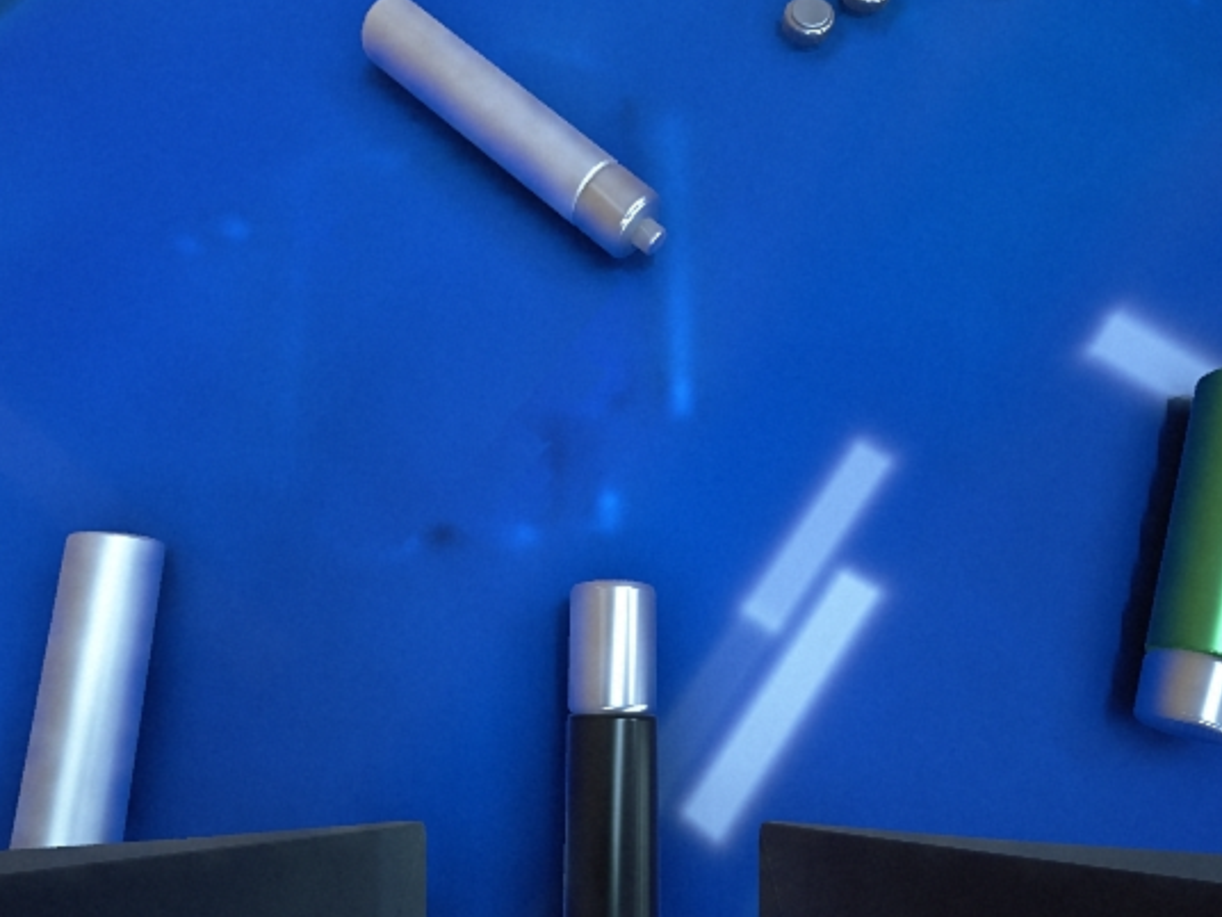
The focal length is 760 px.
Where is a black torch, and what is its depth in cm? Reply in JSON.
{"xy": [621, 694], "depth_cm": 10.1}
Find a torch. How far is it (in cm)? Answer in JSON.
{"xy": [420, 39], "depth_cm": 13.1}
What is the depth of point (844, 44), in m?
0.147
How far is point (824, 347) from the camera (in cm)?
12.9
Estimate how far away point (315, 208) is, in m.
0.137
